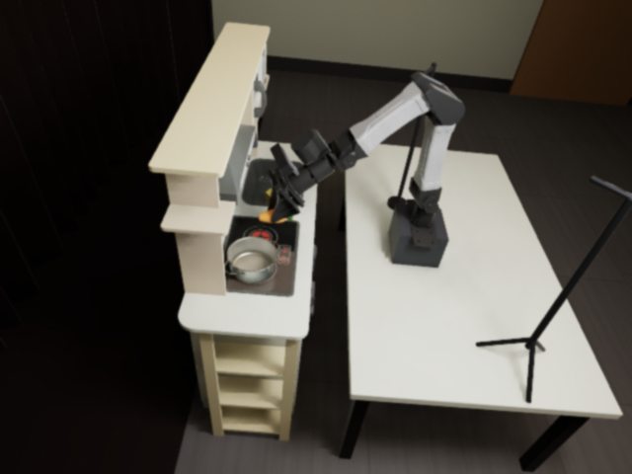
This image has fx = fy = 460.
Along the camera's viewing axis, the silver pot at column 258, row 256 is 3.8 ft out.
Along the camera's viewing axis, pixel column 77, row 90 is 6.1 ft out.
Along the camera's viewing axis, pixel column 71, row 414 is 4.5 ft out.
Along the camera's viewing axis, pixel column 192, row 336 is 3.9 ft out.
